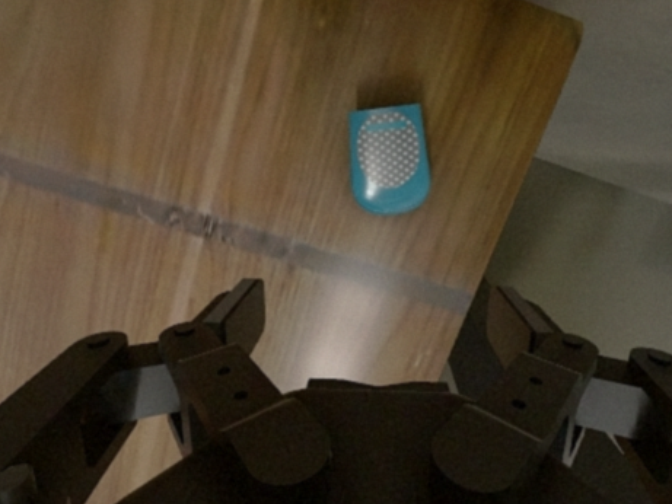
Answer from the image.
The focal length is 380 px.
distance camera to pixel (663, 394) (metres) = 0.076
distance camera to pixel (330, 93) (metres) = 0.259
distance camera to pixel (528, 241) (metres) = 1.133
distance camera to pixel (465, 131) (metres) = 0.256
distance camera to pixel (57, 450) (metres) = 0.078
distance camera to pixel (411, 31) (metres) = 0.240
